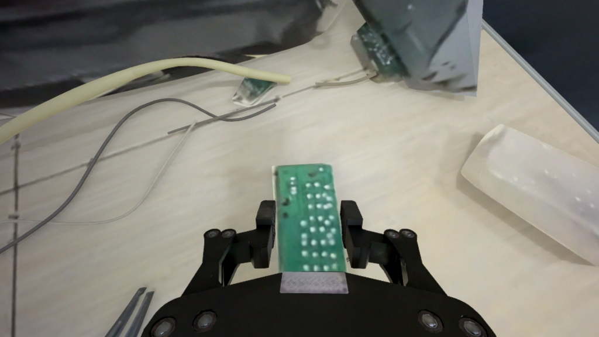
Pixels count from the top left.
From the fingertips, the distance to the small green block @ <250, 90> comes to 11.9 cm.
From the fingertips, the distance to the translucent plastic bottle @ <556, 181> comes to 16.2 cm.
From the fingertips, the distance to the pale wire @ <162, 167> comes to 11.2 cm.
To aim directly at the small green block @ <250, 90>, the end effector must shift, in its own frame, up.
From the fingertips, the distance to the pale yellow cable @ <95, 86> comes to 14.8 cm.
